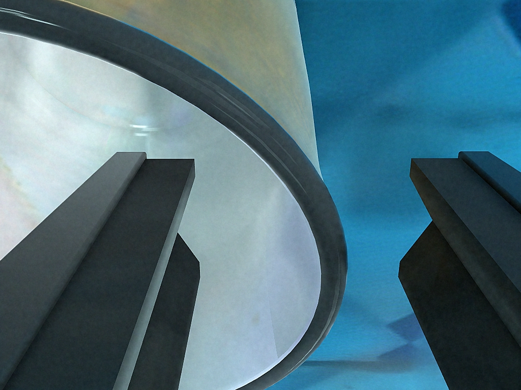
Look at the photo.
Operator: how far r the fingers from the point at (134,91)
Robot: 7.4 centimeters
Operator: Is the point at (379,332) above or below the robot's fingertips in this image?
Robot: Below
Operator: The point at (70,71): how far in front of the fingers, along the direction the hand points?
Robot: 6.0 centimeters
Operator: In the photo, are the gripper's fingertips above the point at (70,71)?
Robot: No
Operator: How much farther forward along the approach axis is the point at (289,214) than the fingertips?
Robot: 0.7 centimeters
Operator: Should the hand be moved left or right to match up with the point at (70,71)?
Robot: Left
